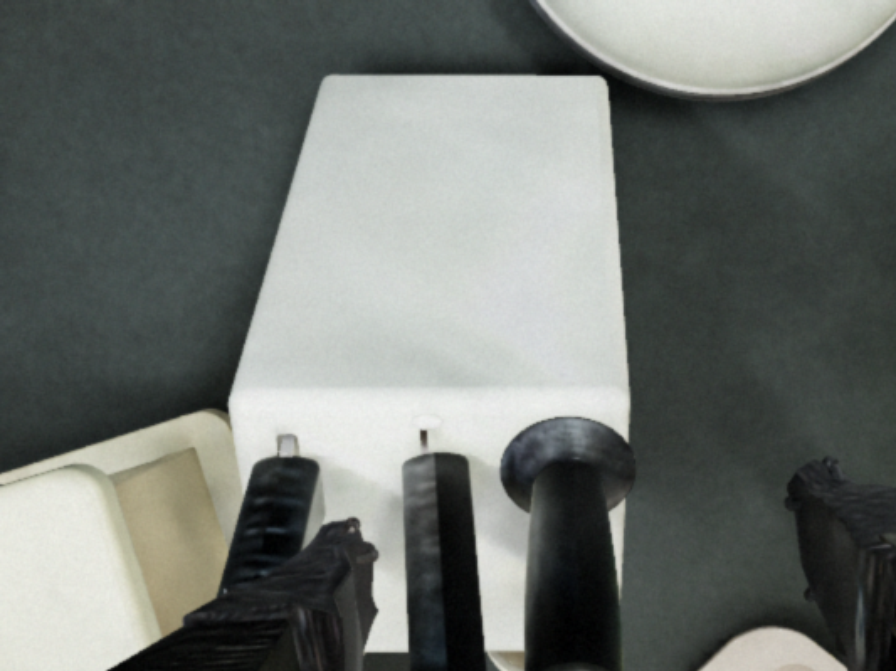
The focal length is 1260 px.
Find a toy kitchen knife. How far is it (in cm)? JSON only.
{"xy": [432, 607], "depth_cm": 19.5}
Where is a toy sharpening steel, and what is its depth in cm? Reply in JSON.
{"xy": [538, 470], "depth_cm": 22.0}
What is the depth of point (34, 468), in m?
0.344
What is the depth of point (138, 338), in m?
0.353
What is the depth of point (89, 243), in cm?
35.2
